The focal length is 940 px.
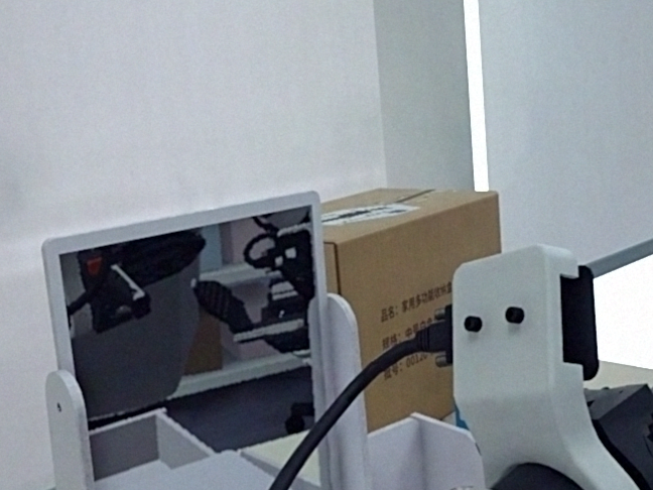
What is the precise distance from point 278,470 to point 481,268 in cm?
23.5

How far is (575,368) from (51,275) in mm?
237

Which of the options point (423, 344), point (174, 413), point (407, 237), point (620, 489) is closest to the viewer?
point (620, 489)

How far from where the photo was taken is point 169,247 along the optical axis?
1.491 ft

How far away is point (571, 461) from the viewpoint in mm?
290

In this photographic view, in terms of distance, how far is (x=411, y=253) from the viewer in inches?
36.46

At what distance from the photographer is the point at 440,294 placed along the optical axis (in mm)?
970

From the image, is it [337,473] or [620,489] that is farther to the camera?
[337,473]

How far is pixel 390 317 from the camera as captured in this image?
90.6 cm

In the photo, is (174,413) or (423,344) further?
(174,413)

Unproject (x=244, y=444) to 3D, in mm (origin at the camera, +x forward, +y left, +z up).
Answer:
(496, 43, -105)

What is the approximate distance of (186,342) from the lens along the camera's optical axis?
46.7cm

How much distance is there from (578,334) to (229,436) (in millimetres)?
232

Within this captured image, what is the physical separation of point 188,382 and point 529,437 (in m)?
0.216

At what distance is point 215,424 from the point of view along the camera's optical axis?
48.3cm

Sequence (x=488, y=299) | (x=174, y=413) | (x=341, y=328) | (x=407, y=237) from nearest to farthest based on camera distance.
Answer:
(x=488, y=299), (x=174, y=413), (x=341, y=328), (x=407, y=237)

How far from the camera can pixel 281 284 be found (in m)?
0.497

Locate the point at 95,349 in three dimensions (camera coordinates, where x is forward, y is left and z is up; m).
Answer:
(0.438, 0.107, -0.048)

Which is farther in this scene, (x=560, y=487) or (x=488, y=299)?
(x=488, y=299)

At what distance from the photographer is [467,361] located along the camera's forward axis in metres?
0.321

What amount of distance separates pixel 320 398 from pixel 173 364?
0.318ft

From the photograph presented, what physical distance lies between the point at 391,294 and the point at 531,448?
0.603 metres

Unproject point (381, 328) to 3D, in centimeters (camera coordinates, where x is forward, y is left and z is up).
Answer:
(89.6, -5.2, -7.9)
